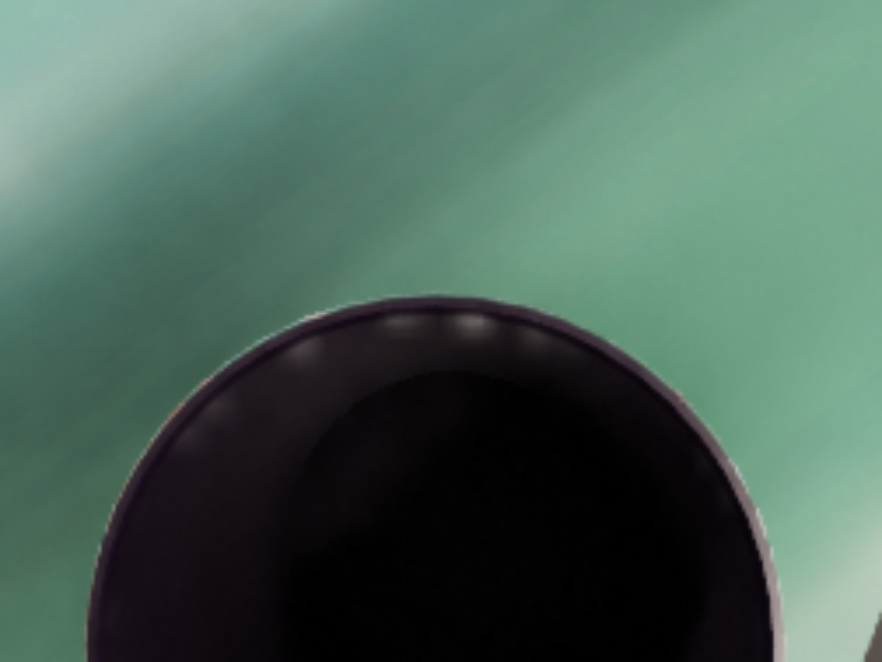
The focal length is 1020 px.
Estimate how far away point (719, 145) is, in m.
0.191
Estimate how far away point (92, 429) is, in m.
0.189
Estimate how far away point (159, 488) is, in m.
0.093
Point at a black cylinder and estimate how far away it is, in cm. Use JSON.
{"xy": [484, 597], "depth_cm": 17.5}
